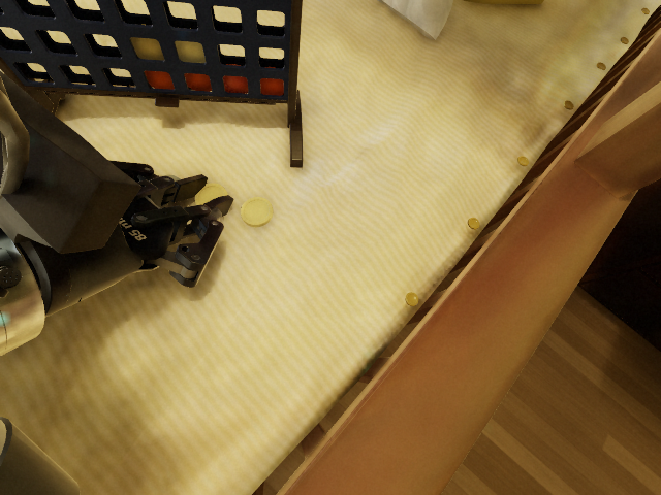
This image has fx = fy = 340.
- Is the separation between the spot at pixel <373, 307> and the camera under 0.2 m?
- No.
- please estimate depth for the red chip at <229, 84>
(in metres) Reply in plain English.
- Looks like 0.336 m.
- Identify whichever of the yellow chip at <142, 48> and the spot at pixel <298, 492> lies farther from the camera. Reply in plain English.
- It would be the yellow chip at <142, 48>.
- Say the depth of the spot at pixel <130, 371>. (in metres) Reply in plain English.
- I'd estimate 0.270 m.
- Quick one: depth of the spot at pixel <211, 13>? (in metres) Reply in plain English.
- Approximately 0.268 m.
